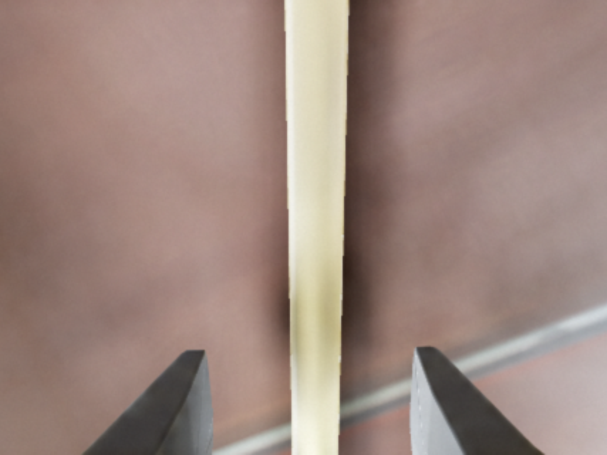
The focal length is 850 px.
> Let me know the depth of the surface at x=444, y=434.
about 89mm
> Let me know the depth of the yellow rod @ x=314, y=263.
about 108mm
> Let me know the depth of the surface at x=404, y=155.
about 106mm
> Let me know the depth of the surface at x=364, y=441.
about 132mm
> Let me know the depth of the surface at x=239, y=154.
about 106mm
> Let me know the depth of the surface at x=380, y=354.
about 123mm
> Can you tell how far the surface at x=528, y=66 is from the camera?
about 100mm
